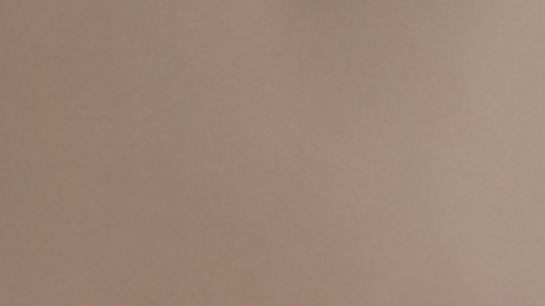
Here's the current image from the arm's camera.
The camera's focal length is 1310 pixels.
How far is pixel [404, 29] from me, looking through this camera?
370 millimetres

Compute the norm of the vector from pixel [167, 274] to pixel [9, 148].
60 millimetres

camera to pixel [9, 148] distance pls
365 millimetres

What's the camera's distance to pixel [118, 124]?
365 millimetres

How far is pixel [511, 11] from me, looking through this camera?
369 millimetres

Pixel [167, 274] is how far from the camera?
343 millimetres

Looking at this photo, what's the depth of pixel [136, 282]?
343 millimetres

